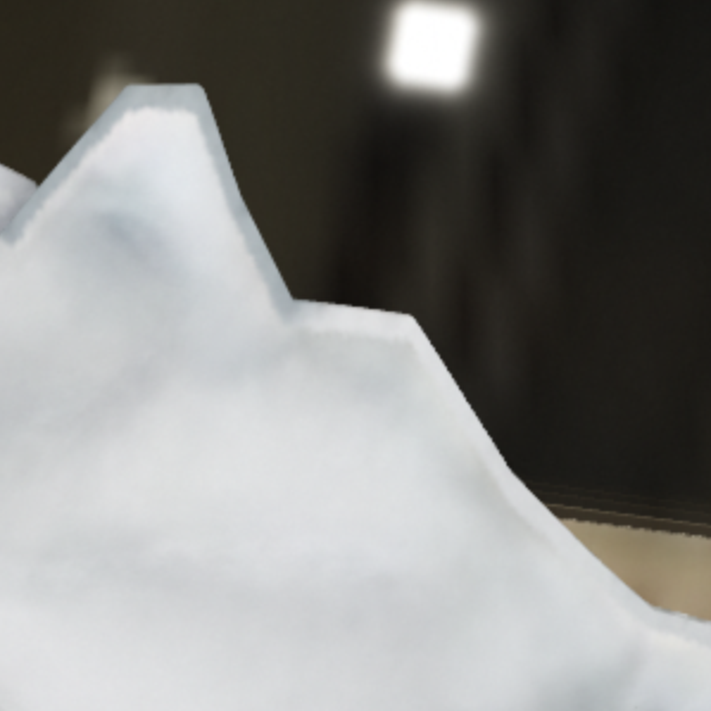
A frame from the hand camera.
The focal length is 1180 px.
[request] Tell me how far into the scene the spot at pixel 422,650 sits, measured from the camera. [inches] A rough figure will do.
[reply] 5 in.
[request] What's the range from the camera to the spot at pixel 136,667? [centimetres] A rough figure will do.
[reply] 12 cm.
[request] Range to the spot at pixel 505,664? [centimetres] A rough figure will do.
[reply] 13 cm.
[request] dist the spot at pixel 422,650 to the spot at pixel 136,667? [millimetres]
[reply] 29 mm.
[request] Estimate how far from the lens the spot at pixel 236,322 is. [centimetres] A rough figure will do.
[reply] 12 cm.
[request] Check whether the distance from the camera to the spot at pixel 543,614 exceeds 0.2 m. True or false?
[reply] False.
